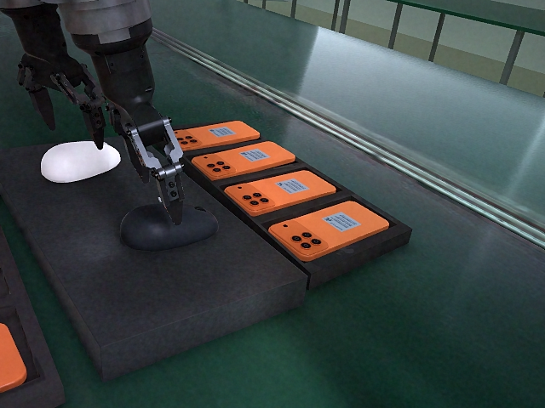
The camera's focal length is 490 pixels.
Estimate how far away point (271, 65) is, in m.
1.487
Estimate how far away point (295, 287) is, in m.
0.509
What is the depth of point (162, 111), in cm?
101.8
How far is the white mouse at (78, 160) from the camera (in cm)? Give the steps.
Real size ≈ 10.8 cm
Endpoints: (41, 167), (119, 154)
Apparent size = sqrt((119 - 41)^2 + (167 - 154)^2) = 79 px
Depth = focal length * real size / apparent size = 490 * 10.8 / 79 = 67.0 cm
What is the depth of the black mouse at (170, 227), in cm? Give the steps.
Real size ≈ 10.9 cm
Endpoints: (120, 227), (218, 227)
Apparent size = 218 - 120 = 98 px
Depth = focal length * real size / apparent size = 490 * 10.9 / 98 = 54.5 cm
